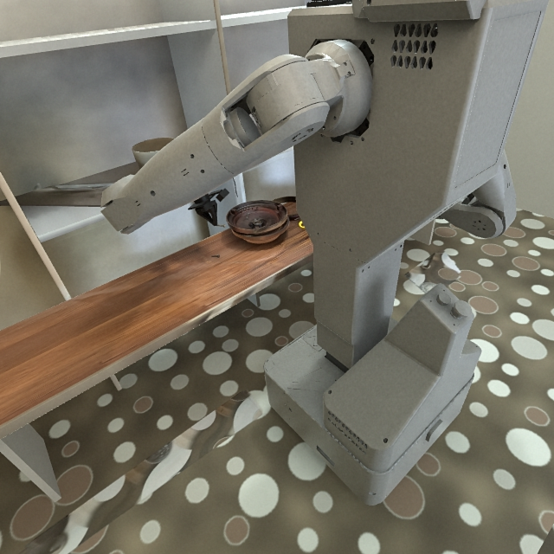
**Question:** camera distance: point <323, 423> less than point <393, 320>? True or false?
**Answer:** True

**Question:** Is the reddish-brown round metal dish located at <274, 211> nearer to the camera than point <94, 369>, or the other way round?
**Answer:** Point <94, 369>.

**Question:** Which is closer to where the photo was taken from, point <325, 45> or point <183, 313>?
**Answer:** It looks like point <325, 45> is nearer.

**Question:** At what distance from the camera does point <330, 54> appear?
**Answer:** I'd say 59.7 cm.

